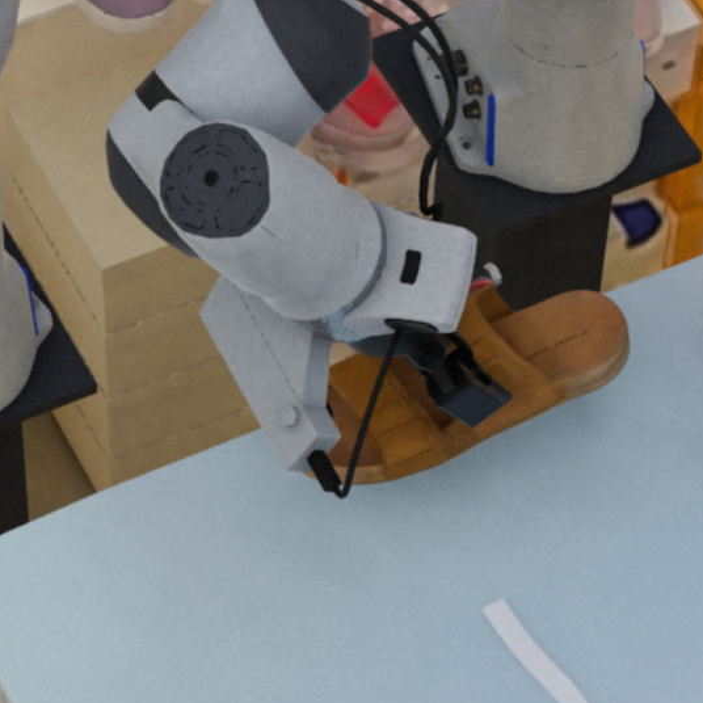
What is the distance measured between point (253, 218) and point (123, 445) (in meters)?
1.70

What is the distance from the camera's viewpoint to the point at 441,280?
7.191 feet

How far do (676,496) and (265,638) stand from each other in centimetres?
30.0

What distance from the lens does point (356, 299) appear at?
2.19m

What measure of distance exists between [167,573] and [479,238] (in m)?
0.83

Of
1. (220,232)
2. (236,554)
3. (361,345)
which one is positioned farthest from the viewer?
(236,554)

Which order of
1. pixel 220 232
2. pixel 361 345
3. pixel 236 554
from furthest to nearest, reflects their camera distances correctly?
pixel 236 554
pixel 361 345
pixel 220 232

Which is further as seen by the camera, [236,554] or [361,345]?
[236,554]

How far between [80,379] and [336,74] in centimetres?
76.5

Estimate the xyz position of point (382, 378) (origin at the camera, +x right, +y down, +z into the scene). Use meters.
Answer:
(0.019, 0.016, 2.198)

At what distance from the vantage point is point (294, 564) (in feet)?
7.90

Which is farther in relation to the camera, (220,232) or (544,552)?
(544,552)

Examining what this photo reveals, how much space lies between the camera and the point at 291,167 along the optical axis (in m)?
2.12

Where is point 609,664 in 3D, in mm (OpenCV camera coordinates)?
(168, 204, 2366)

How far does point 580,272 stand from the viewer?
322.0 cm

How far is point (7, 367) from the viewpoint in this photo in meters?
2.85

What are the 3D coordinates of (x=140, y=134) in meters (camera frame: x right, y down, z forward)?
(-0.126, -0.130, 2.175)

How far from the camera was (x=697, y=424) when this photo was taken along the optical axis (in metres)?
2.49

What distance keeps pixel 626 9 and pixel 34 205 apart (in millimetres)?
980

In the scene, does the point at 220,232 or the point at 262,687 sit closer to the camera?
the point at 220,232

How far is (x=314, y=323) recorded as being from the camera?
220.8cm

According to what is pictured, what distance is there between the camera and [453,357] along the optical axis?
2326 millimetres

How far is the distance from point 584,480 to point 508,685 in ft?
0.57
